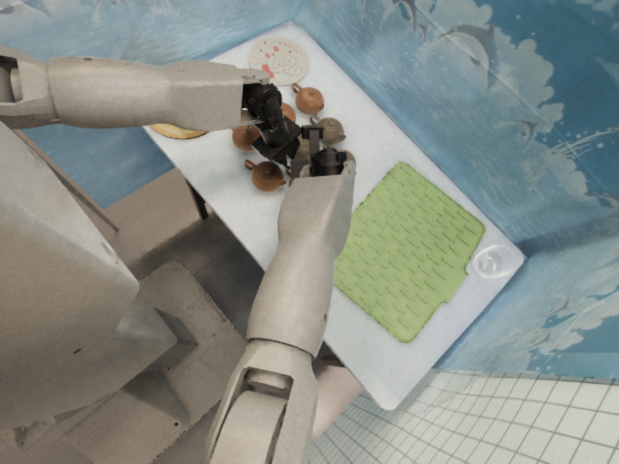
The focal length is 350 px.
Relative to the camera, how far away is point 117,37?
0.776 m

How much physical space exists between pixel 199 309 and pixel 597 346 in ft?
3.617

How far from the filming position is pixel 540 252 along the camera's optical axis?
2.987 feet

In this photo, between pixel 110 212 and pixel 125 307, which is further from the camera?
pixel 110 212

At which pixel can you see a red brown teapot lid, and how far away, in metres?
(271,175), 0.852 metres

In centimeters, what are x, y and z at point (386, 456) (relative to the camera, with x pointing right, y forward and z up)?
(15.2, 69.8, -44.6)

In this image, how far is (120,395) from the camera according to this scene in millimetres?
937

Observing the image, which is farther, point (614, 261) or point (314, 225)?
point (614, 261)

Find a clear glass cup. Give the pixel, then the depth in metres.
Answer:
[499,256], 0.894 metres

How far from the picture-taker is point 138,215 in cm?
156.8

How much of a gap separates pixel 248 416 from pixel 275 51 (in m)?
0.980

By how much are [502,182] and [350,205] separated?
496 millimetres

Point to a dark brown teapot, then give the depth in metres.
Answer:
(337, 136), 0.929 metres

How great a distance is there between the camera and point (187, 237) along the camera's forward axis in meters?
1.567

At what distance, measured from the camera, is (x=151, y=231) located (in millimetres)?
1552

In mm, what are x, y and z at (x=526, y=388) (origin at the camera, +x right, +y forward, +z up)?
(333, 540, -240)

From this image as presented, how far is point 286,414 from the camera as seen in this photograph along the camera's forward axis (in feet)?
1.253

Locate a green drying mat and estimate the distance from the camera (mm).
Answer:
(425, 250), 897 mm

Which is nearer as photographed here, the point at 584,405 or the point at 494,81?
the point at 584,405

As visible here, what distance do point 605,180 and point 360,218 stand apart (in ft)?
1.633

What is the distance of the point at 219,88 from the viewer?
0.575 metres
